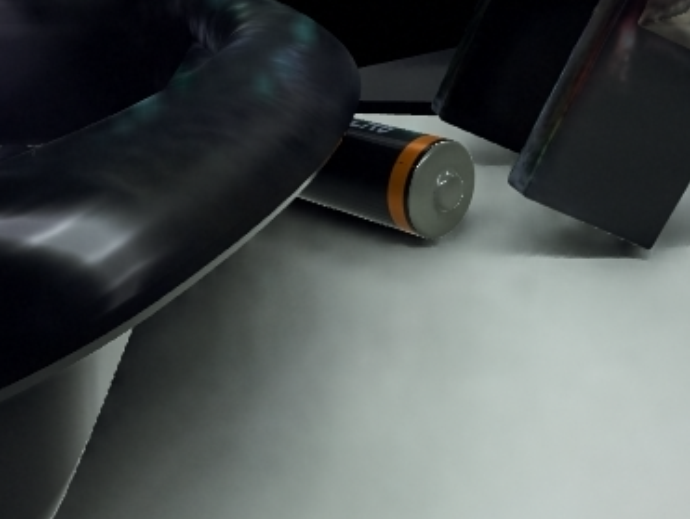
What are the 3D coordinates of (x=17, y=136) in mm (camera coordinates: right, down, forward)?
(-60, -22, 162)

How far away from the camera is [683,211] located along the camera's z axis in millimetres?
128

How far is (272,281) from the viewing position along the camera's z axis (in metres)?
0.111

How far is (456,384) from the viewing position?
8.6 cm

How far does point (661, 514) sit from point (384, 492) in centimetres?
2.3

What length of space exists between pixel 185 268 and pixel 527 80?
112 millimetres

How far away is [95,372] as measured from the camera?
0.231ft

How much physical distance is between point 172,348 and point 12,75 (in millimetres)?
85

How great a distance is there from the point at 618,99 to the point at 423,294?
34 millimetres

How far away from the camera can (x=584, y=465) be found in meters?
0.073

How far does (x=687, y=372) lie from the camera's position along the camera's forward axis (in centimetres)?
8.5

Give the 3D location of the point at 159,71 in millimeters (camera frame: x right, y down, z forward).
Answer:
(-32, -33, 152)

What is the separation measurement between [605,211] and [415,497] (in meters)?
0.054

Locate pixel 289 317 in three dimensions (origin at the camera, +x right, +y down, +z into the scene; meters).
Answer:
(-0.006, 0.007, 0.101)

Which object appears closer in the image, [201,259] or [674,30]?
[201,259]

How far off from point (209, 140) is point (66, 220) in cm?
1.5

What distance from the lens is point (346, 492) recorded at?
0.234 feet

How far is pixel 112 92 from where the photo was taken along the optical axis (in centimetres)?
15.9

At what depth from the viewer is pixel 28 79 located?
0.516ft
